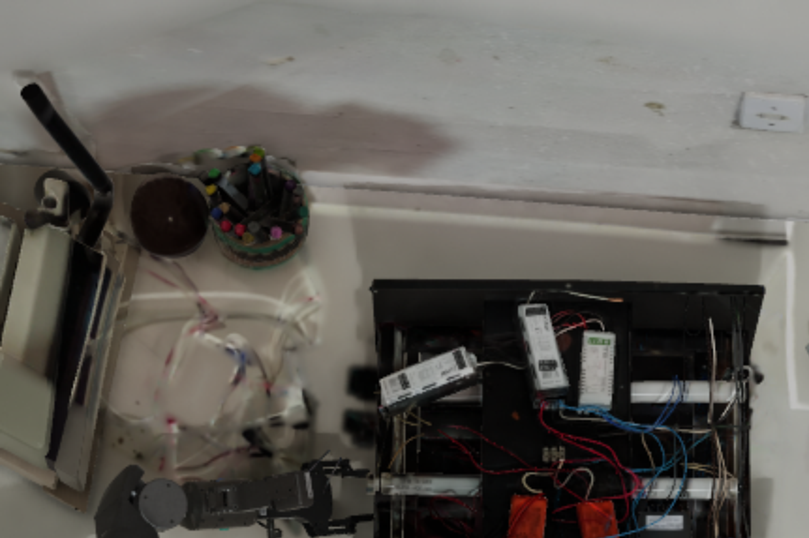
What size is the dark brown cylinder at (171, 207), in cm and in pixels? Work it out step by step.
Actual size ~ 10.1 cm
Opposite edges: (159, 256), (179, 176)
Apparent size = sqrt((179 - 159)**2 + (256 - 176)**2) = 82 px
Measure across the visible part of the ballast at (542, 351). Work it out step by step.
Actual size ~ 11.2 cm
Opposite edges: (532, 303), (553, 397)
Apparent size = sqrt((553 - 532)**2 + (397 - 303)**2) = 96 px
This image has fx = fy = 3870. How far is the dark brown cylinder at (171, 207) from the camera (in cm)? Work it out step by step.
Distance = focal length * actual size / apparent size = 3870 * 10.1 / 82 = 476.7 cm
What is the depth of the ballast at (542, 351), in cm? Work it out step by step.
Distance = focal length * actual size / apparent size = 3870 * 11.2 / 96 = 451.5 cm
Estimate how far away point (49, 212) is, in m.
4.614
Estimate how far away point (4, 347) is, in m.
4.580
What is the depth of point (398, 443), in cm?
456.3
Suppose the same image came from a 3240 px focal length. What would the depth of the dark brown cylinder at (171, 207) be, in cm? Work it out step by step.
Distance = focal length * actual size / apparent size = 3240 * 10.1 / 82 = 399.1 cm
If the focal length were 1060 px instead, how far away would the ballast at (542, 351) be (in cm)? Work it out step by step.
Distance = focal length * actual size / apparent size = 1060 * 11.2 / 96 = 123.7 cm
